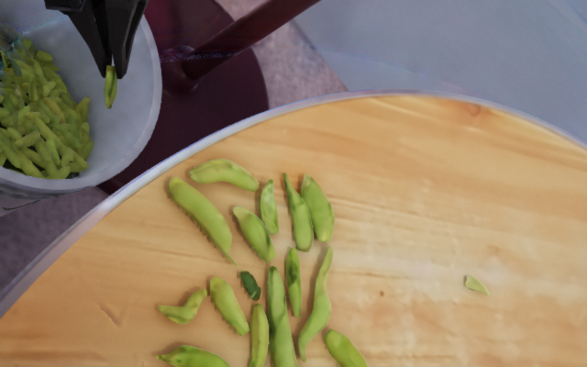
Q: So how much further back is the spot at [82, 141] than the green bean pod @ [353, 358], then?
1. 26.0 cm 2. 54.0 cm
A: 2
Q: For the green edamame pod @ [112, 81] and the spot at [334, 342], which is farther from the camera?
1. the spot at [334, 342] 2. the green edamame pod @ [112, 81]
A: 2
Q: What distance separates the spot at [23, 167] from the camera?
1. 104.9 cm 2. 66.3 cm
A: 1
